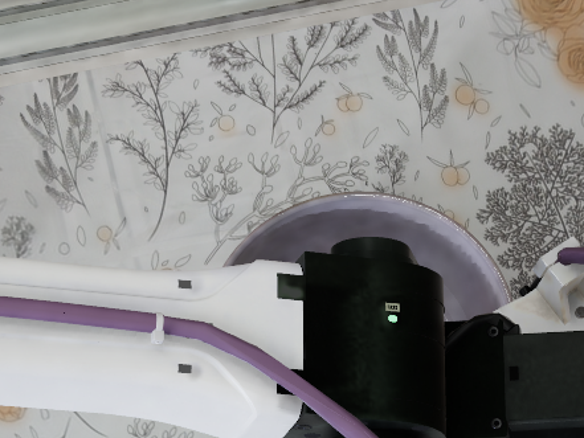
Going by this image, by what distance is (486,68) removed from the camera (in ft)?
5.308

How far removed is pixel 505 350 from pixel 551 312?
12.5cm

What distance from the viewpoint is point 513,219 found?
1.587 metres

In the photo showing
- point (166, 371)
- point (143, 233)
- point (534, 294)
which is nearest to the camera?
point (166, 371)

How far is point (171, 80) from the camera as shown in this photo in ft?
5.296

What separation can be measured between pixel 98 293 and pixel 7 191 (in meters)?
0.480

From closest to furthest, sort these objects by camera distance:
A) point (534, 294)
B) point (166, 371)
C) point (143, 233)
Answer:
point (166, 371) → point (534, 294) → point (143, 233)

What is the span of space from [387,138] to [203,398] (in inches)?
19.57

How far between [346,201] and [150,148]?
0.157 metres

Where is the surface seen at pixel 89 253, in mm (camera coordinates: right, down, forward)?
(-107, 18, 1579)

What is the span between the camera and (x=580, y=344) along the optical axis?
1.189m

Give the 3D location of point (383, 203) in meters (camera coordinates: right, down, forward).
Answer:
(0.046, -0.008, 1.484)

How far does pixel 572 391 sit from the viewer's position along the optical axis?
1183mm

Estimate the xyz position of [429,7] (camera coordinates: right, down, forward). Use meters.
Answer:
(0.075, -0.116, 1.630)

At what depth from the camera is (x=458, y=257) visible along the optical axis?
1493 mm

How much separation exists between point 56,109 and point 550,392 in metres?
0.498

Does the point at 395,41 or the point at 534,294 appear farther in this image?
the point at 395,41

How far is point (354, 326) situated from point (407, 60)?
0.494 metres

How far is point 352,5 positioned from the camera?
1.694m

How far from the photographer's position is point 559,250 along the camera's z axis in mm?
1302

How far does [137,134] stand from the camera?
1.603 meters

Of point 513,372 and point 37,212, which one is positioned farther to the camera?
point 37,212

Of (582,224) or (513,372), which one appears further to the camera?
(582,224)
